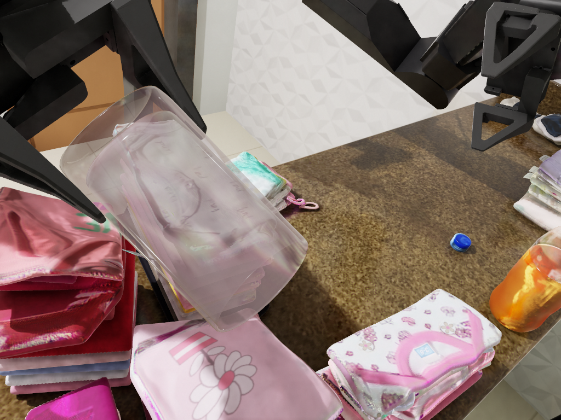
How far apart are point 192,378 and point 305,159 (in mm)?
598

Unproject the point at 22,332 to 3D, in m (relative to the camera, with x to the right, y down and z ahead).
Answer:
(-0.222, 0.106, 0.369)

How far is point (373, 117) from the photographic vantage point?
5.899 ft

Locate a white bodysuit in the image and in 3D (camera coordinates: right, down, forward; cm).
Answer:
(397,358), at (12.9, 16.4, 47.1)

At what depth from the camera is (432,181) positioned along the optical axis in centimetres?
93.0

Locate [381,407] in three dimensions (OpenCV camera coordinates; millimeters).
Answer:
(98, 194, 418)

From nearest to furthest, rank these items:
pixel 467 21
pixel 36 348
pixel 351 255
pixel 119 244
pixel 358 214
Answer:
pixel 36 348, pixel 119 244, pixel 467 21, pixel 351 255, pixel 358 214

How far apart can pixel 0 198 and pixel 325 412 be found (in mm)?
372

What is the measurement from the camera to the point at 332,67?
1894 mm

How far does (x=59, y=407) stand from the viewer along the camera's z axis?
388mm

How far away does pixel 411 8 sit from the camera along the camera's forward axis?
1512 millimetres

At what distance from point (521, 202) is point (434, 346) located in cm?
54.3

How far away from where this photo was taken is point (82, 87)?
25.8 centimetres

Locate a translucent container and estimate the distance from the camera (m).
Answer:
[209,256], 0.212 m

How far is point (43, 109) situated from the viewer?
0.245 meters

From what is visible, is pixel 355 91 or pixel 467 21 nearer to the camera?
pixel 467 21

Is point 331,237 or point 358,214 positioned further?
point 358,214

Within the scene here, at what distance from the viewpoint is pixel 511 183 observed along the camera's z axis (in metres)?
0.984

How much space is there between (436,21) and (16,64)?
1504 millimetres
